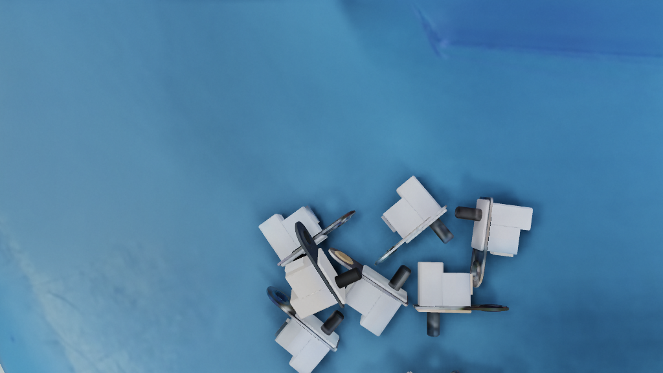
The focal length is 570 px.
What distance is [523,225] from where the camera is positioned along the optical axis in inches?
9.89

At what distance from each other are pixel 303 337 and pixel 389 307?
41 millimetres

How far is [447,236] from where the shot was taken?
25.3 cm

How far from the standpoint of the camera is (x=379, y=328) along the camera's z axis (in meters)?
0.254

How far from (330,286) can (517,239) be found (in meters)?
0.086

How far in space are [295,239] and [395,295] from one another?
5.1 centimetres

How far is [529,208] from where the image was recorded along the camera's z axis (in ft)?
0.826

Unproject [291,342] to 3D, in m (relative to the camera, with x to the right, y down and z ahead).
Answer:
(-0.018, 0.071, 0.256)

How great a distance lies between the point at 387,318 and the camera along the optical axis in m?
0.254

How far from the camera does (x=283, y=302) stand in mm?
256

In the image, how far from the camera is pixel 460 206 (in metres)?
0.254

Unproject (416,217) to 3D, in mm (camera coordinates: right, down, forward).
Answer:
(38, 14, 252)

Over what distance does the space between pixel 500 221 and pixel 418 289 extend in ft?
0.158

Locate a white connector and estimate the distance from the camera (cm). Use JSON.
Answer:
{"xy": [320, 282], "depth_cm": 24.3}

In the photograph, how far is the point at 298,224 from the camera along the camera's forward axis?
240mm
